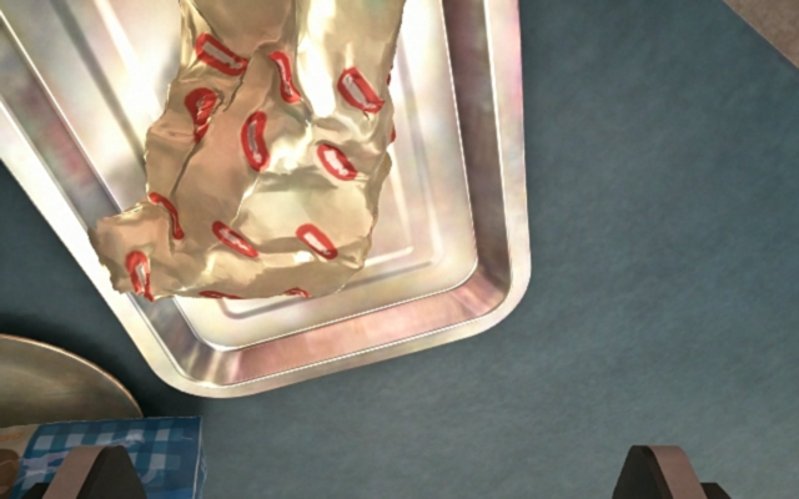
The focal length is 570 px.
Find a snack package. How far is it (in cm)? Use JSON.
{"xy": [219, 185], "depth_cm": 18.3}
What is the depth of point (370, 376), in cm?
31.8
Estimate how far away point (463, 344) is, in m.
0.318
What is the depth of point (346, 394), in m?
0.324
